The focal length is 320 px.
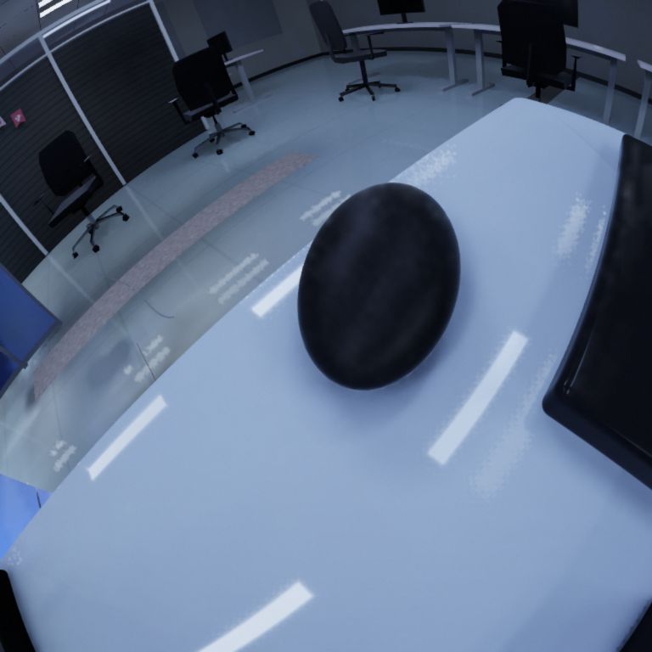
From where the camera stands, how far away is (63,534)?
0.101 meters

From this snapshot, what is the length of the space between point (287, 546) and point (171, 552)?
0.050 metres

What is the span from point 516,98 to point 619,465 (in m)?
0.404

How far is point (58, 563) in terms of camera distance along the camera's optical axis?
9.1 cm

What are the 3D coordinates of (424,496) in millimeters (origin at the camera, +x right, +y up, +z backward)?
(32, -56, -90)

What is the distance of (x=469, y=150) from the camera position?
20.4cm

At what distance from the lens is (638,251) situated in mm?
95

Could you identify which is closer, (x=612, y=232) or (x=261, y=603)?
(x=261, y=603)

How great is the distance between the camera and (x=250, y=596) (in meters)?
0.080

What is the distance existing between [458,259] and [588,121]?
0.338 metres

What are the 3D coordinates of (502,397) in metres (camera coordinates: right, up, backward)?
(0.064, -0.026, -0.102)

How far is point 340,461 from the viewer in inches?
4.09

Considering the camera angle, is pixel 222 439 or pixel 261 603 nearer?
pixel 261 603

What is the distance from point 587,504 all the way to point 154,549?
0.538ft

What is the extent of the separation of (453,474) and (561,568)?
0.055m

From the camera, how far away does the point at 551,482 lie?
0.079 m

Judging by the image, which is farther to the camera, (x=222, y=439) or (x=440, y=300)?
(x=222, y=439)

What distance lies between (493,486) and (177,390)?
5.42 inches

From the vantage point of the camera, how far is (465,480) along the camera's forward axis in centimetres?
9.0

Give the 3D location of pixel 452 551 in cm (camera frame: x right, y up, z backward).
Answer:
(4.0, -7.1, -7.7)

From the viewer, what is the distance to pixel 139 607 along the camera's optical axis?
78 millimetres
